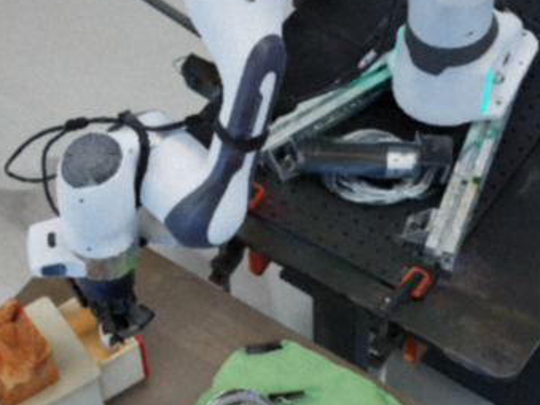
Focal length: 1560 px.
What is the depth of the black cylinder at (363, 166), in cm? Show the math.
Real span ≈ 20.8 cm
Edges: (296, 166), (450, 166)
Span in pixels = 450 - 296 = 154 px
Distance = focal length * real span / span in pixels = 1560 * 20.8 / 154 = 210.7 cm
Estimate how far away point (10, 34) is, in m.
3.490
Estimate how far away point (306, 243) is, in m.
2.133
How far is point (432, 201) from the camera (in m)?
2.140
